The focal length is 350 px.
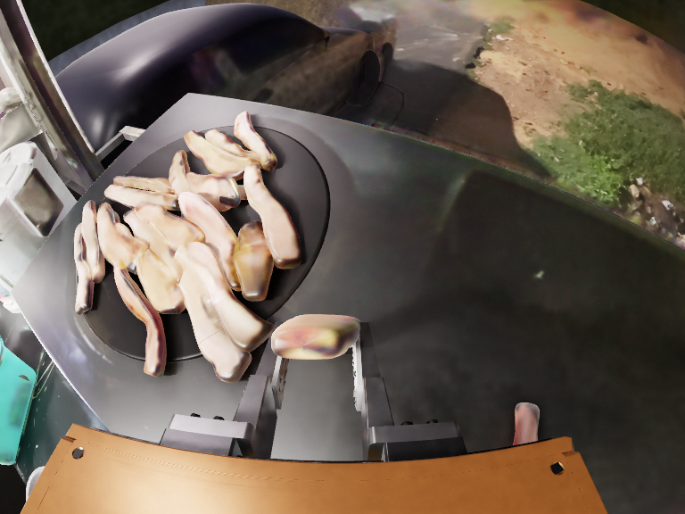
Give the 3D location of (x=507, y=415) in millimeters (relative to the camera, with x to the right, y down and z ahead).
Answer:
(123, 118, 222)

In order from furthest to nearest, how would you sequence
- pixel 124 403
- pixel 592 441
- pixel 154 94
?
pixel 154 94, pixel 124 403, pixel 592 441

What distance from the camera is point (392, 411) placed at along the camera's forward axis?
0.772ft

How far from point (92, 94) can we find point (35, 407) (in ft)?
5.475

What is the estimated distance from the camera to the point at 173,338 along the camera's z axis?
0.278 m

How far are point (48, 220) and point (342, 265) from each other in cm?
43.8

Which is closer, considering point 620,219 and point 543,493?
point 543,493

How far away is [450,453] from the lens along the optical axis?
8.3 centimetres

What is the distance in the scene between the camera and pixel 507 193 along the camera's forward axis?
0.330 m

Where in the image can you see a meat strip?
(342, 330)

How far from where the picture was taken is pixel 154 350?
0.254 metres

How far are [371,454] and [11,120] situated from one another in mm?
737

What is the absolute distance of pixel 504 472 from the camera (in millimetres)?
72

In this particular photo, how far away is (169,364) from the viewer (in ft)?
0.879

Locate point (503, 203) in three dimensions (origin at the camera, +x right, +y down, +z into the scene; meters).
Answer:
(0.162, -0.053, 0.323)

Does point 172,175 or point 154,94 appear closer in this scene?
point 172,175

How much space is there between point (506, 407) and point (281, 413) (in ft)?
0.555

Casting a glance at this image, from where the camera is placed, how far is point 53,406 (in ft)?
1.164
